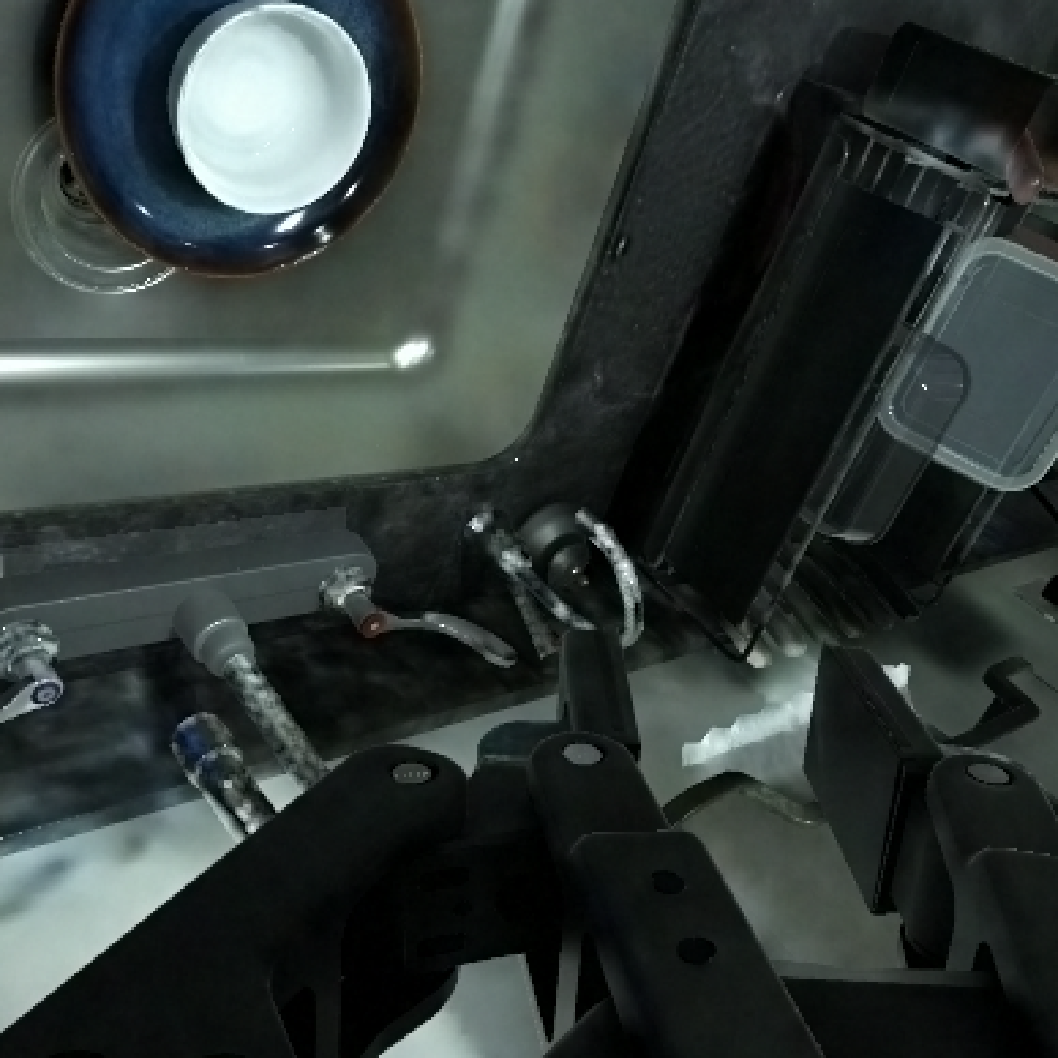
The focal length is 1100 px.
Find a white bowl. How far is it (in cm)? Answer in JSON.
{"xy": [238, 118], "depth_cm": 65.6}
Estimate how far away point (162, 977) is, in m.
0.085
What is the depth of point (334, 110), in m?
0.669
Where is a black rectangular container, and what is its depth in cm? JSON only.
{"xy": [789, 320], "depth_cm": 75.0}
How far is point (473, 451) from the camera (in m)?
0.798
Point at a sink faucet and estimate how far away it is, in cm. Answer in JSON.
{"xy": [241, 797], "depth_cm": 42.1}
